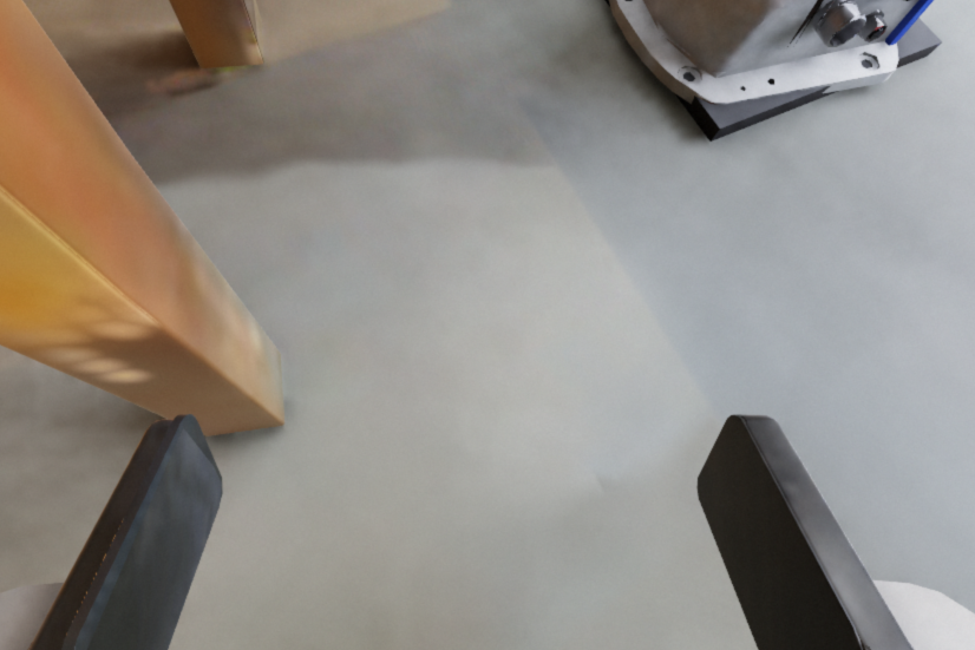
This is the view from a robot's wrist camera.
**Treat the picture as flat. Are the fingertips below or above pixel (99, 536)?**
above

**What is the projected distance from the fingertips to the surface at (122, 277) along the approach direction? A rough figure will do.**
about 0.04 metres

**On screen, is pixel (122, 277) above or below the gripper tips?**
above

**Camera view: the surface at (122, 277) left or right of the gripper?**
left

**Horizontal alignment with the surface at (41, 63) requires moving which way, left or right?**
left

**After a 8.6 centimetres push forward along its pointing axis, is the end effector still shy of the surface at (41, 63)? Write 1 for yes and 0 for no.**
0

